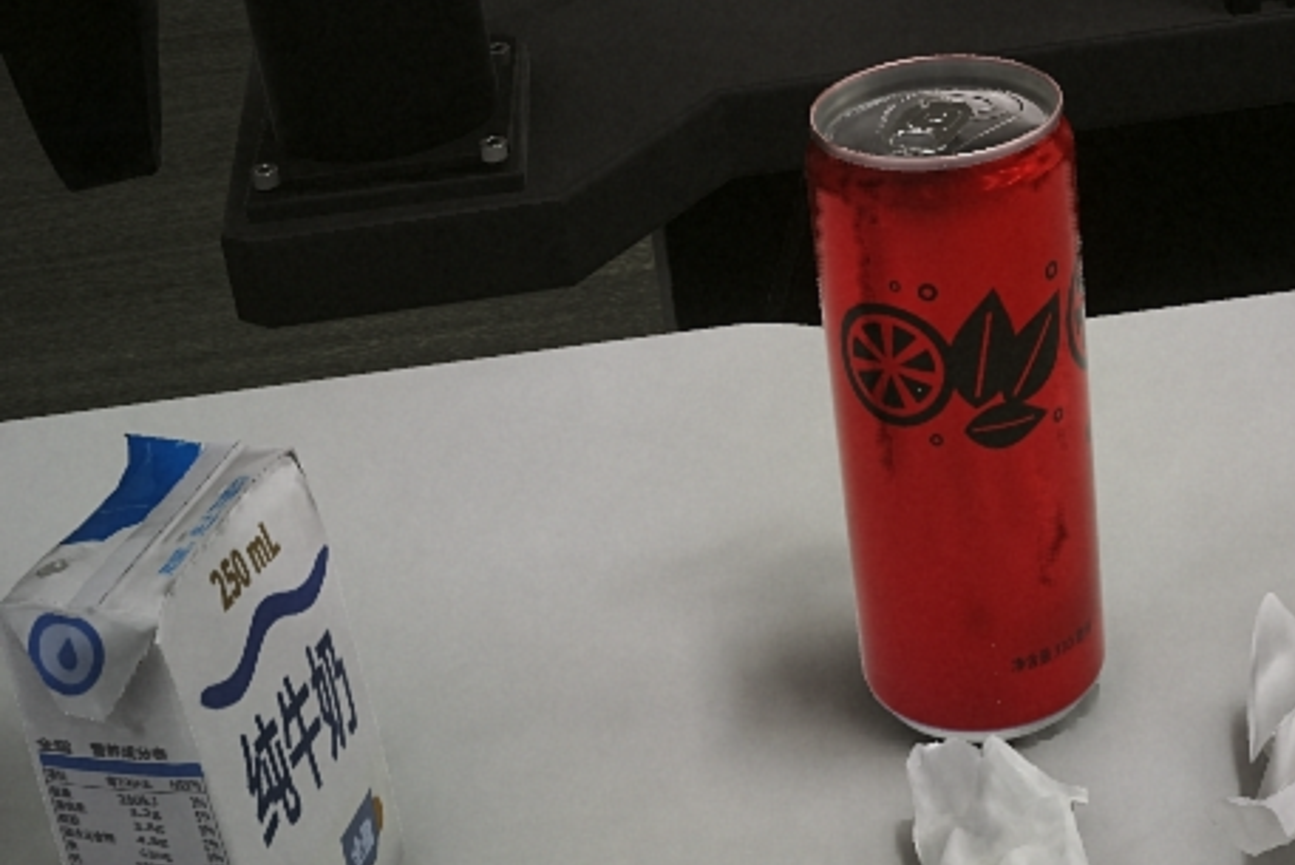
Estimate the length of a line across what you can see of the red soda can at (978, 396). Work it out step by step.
Actual span ≈ 5.6 cm
Opposite edges: (833, 412), (1090, 384)
Apparent span = √((1090 - 833)² + (412 - 384)²) = 259 px
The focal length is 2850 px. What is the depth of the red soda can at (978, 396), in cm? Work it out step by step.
Depth = focal length · actual span / apparent span = 2850 · 5.6 / 259 = 61.6 cm
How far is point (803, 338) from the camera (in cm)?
82.4
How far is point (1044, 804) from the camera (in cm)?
58.7
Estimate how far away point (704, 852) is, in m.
0.622
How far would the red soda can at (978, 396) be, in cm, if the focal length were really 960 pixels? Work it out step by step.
Depth = focal length · actual span / apparent span = 960 · 5.6 / 259 = 20.8 cm
